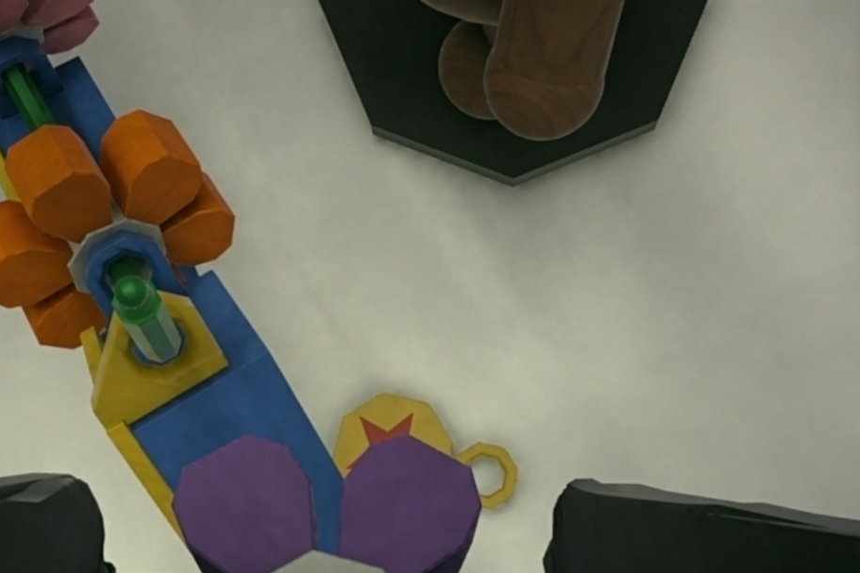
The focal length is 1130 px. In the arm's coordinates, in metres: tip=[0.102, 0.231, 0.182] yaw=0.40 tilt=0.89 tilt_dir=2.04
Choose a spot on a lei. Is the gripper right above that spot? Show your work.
Lei: pixel (148, 336)
Where the gripper would land: (429, 546)
Gap right in the image ≈ -0.022 m
Gap up in the image ≈ 0.016 m
Image right, in the arm's axes = (cos(yaw), sin(yaw)) = (cos(0.40), sin(0.40)) = (0.921, 0.389)
Image up, in the arm's axes = (-sin(yaw), cos(yaw)) = (-0.389, 0.921)
Move = gap right × image right + gap up × image up = -0.022 × (0.921, 0.389) + 0.016 × (-0.389, 0.921) = (-0.026, 0.006) m
Target = tip + move = (0.102, 0.231) + (-0.026, 0.006) = (0.076, 0.237) m
Distance to move = √((-0.026)² + 0.006²) = 0.027 m
Lined up (within 0.02 m)? 0.027 ≥ 0.02, so no
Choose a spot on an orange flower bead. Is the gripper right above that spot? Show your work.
Orange flower bead: pixel (44, 280)
Where the gripper would land: (429, 546)
Gap right in the image ≈ -0.058 m
Gap up in the image ≈ 0.039 m
Image right, in the arm's axes = (cos(yaw), sin(yaw)) = (cos(0.40), sin(0.40)) = (0.921, 0.389)
Image up, in the arm's axes = (-sin(yaw), cos(yaw)) = (-0.389, 0.921)
Move = gap right × image right + gap up × image up = -0.058 × (0.921, 0.389) + 0.039 × (-0.389, 0.921) = (-0.069, 0.013) m
Target = tip + move = (0.102, 0.231) + (-0.069, 0.013) = (0.033, 0.244) m
Distance to move = √((-0.069)² + 0.013²) = 0.070 m
Lined up (within 0.02 m)? 0.070 ≥ 0.02, so no
